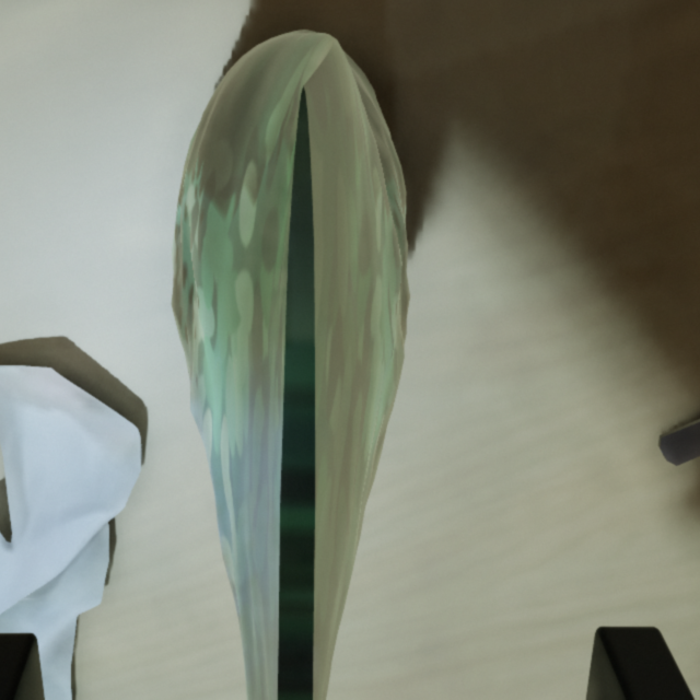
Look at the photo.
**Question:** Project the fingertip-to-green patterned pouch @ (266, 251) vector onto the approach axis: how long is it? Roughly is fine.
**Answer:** 4 centimeters

